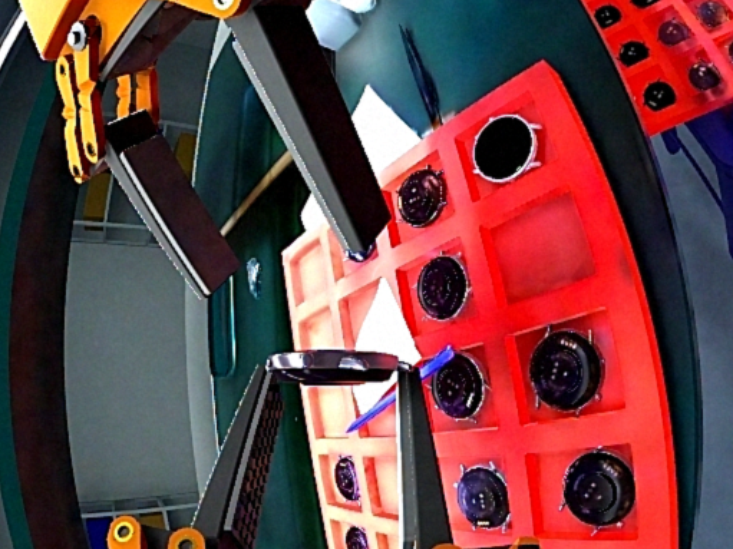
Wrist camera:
Please report the distance between the lens and point 23,453. Answer in cm. Answer in a sentence.
The distance between the lens and point 23,453 is 21.0 cm.
How much distance separates the camera from point 0,469? Answer in cm. Answer in a sentence.
The estimated depth of point 0,469 from the camera is 17.6 cm.
How far does the camera sit from point 495,351? Answer in cm. Answer in a sentence.
Point 495,351 lies at roughly 21.5 cm from the camera.
